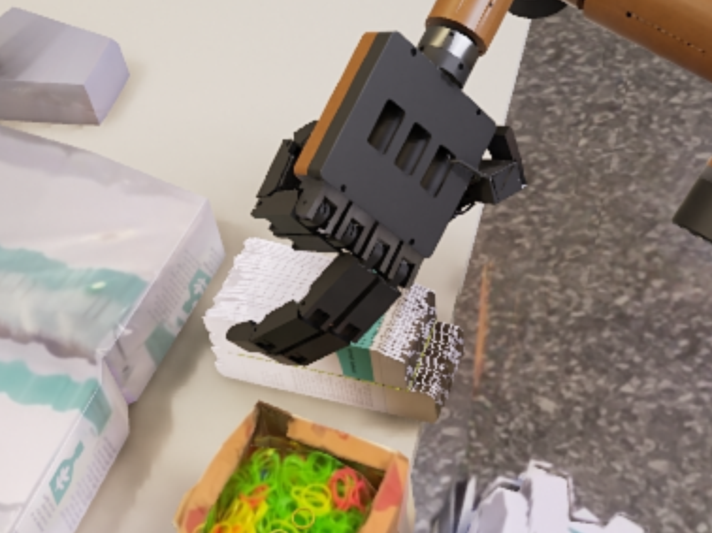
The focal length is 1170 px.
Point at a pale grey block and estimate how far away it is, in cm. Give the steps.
Location: (8, 51)
Opposite edges: (43, 122), (50, 19)
Apparent span = √((50 - 43)² + (122 - 19)²) = 103 px
Real span ≈ 11.8 cm
Depth = focal length × real span / apparent span = 1170 × 11.8 / 103 = 134.0 cm
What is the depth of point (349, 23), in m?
1.33
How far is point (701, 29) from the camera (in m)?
0.85
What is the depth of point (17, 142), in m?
1.18
